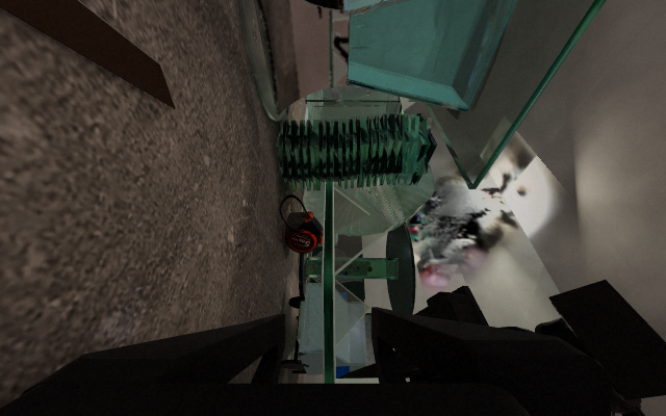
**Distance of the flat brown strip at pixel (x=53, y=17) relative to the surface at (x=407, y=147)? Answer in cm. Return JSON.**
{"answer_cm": 35.0}

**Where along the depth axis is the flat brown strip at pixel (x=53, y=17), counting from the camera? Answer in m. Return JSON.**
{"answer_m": 0.074}

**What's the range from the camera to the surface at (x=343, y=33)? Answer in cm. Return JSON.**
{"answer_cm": 26.9}

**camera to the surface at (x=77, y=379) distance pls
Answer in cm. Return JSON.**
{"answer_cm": 3.4}

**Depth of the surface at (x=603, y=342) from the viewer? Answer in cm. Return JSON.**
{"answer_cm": 10.5}

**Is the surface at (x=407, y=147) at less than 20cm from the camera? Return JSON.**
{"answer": false}

